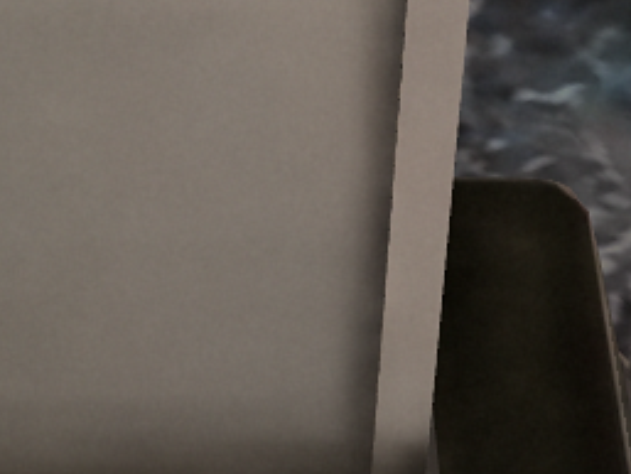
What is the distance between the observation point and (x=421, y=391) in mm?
74

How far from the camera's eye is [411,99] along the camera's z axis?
6.7 centimetres

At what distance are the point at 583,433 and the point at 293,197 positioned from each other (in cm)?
1.4

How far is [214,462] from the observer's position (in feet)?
0.25

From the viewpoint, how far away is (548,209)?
83 mm

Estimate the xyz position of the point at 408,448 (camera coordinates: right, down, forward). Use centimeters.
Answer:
(0.3, 0.7, 7.5)

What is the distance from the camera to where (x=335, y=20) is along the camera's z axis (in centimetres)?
6.6

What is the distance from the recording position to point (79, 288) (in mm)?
70

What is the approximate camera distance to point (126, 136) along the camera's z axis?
0.07 m

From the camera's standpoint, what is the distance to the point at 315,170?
0.226ft

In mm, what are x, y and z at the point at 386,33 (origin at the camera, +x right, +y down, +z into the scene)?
(2, -6, 66)

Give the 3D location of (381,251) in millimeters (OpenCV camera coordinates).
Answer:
(2, 0, 71)

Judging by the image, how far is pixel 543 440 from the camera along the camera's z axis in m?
0.07

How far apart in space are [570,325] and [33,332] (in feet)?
0.07

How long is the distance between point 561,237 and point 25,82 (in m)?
0.03

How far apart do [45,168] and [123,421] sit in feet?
0.03
